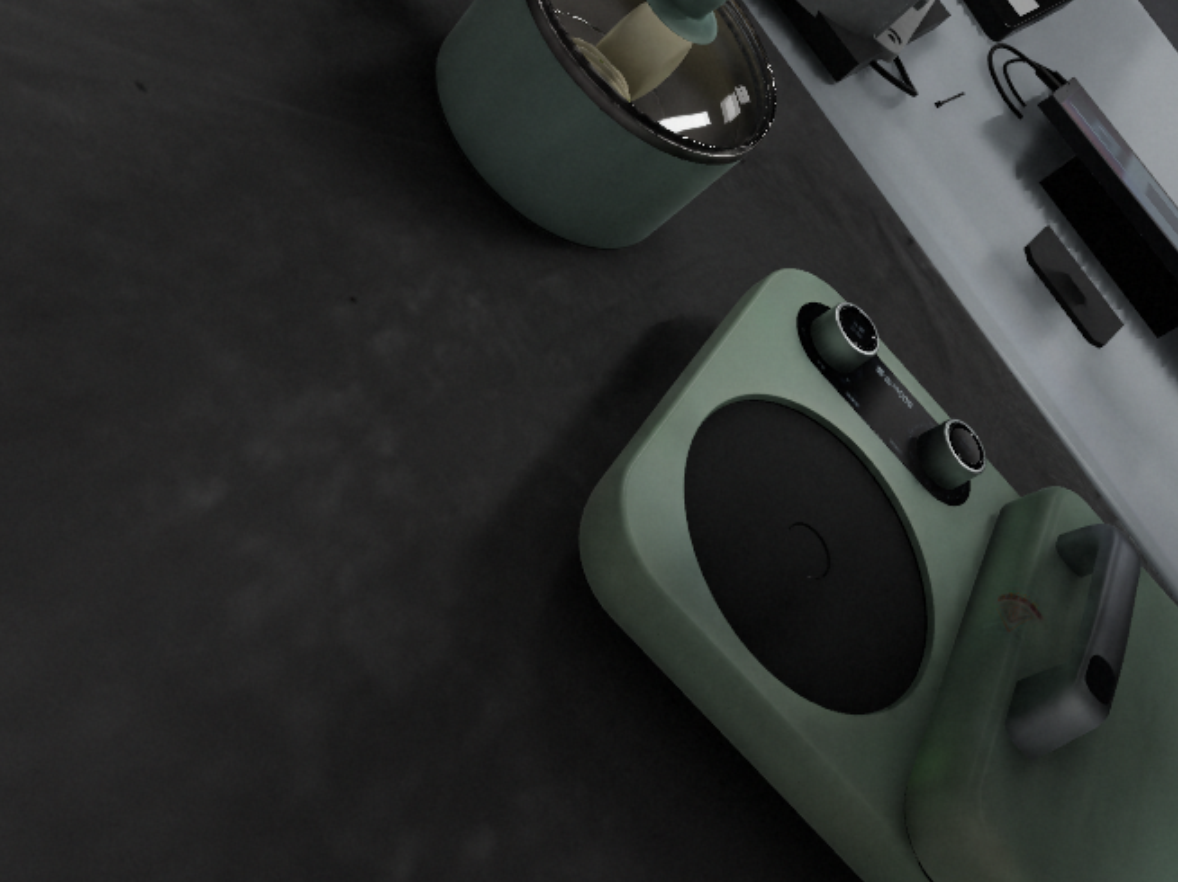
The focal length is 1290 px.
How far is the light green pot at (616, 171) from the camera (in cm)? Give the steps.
Actual size ≈ 14.7 cm
Edge pixels: (466, 10), (675, 214)
Apparent size = √((675 − 466)² + (214 − 10)²) = 292 px
Distance = focal length × actual size / apparent size = 1290 × 14.7 / 292 = 64.9 cm
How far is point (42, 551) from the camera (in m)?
0.433
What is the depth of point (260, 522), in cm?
48.8
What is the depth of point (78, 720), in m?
0.414
